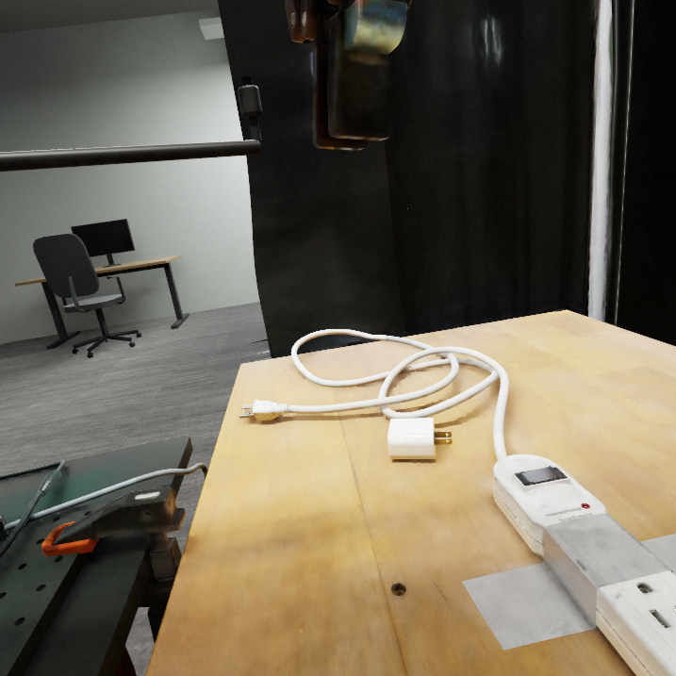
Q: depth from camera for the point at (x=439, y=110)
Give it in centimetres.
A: 71.6 centimetres
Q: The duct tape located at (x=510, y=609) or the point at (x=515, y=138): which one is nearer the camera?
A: The duct tape located at (x=510, y=609)
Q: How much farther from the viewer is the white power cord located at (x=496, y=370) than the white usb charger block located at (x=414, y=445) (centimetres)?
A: 13.1 centimetres
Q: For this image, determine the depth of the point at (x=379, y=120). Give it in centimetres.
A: 15.4 centimetres
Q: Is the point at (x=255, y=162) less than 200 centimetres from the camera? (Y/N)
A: Y
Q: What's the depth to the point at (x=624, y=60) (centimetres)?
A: 65.4 centimetres
